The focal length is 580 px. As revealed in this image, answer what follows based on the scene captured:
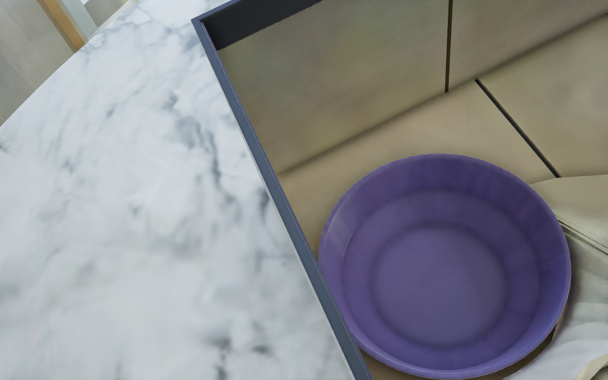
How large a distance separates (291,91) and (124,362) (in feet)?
0.482

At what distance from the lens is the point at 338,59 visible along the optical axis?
10.19 inches

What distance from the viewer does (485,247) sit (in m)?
0.260

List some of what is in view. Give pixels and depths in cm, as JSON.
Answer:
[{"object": "purple bowl", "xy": [464, 257], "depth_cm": 25.9}]

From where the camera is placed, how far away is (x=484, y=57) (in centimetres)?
30.5

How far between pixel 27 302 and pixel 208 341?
102 millimetres

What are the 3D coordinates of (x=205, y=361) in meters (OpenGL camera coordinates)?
(-0.045, -0.078, -0.263)

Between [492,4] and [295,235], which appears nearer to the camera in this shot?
[295,235]

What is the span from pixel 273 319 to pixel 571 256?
0.130 metres

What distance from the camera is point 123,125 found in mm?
349

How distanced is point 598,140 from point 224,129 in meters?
0.195

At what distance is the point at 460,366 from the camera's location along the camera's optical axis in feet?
0.739

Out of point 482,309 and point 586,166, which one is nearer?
point 482,309

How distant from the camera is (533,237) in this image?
0.797ft

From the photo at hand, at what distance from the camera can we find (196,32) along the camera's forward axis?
8.27 inches

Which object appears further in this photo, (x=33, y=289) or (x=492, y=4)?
(x=33, y=289)

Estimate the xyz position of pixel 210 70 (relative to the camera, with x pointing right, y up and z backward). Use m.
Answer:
(-0.058, 0.075, -0.361)

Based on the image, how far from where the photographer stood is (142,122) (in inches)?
13.68
